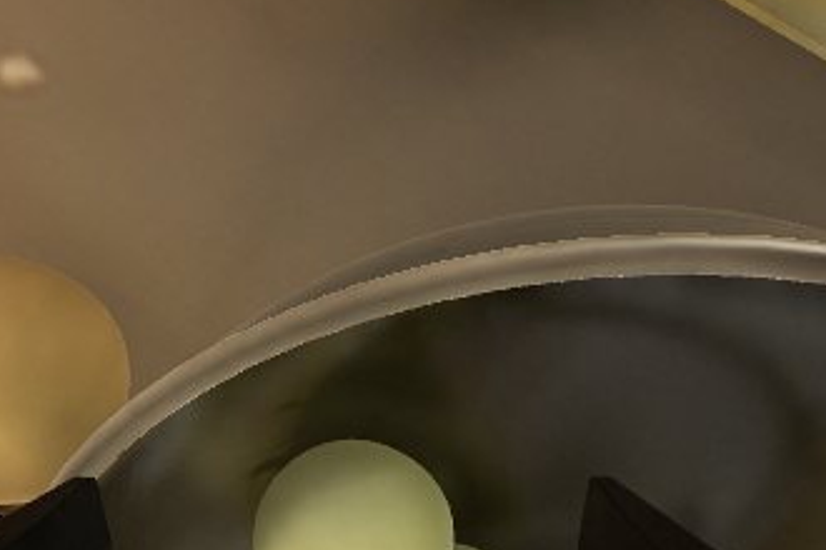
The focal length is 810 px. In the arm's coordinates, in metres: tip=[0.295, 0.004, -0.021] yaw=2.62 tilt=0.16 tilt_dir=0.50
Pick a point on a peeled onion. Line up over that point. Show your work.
Peeled onion: at (374, 518)
Where the gripper would land: (383, 260)
Offset right in the image ≈ -0.002 m
Offset up in the image ≈ -0.076 m
Image right, in the arm's axes = (cos(yaw), sin(yaw)) = (cos(2.62), sin(2.62)) = (-0.867, 0.498)
Image up, in the arm's axes = (-sin(yaw), cos(yaw)) = (-0.498, -0.867)
Move = offset right * image right + offset up * image up = -0.002 * (-0.867, 0.498) + (-0.076) * (-0.498, -0.867) = (0.040, 0.065) m
Goal = tip + move = (0.295, 0.004) + (0.040, 0.065) = (0.335, 0.069) m
Distance to move = sqrt(0.040^2 + 0.065^2) = 0.076 m
Lined up before the move (within 0.02 m)? 0.076 >= 0.02, so no
